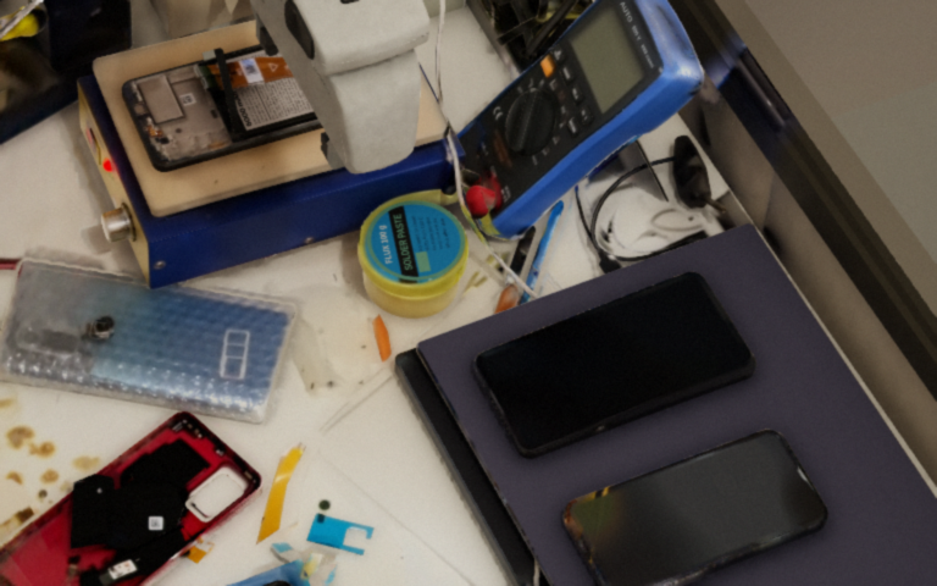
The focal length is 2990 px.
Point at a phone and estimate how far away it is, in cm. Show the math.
Pixel: (628, 541)
Edge pixels: (584, 558), (807, 475)
Size in the image = sqrt((807 - 584)**2 + (558 - 475)**2) = 238 px
Real size ~ 14.5 cm
Distance from the camera = focal length * real size / size in the image = 2990 * 14.5 / 238 = 182.2 cm
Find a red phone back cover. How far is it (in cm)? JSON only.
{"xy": [51, 541], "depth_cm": 172.8}
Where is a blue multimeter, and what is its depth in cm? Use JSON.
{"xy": [521, 158], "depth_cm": 185.2}
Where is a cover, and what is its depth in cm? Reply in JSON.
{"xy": [125, 506], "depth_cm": 173.8}
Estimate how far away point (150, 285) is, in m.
1.823
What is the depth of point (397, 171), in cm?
183.0
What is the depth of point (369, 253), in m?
1.819
